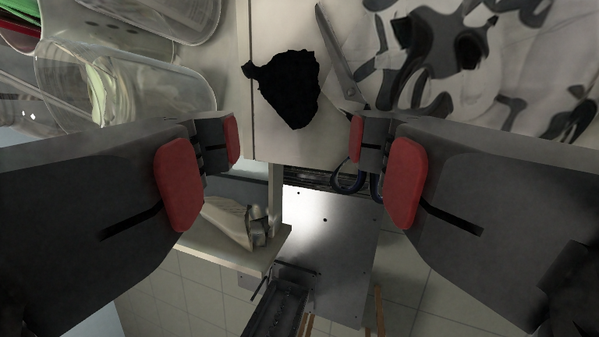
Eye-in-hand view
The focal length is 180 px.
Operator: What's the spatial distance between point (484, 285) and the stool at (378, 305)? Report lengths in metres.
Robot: 1.172m
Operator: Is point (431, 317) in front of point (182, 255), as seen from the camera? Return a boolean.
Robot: true
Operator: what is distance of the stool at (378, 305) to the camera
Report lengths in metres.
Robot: 0.942m
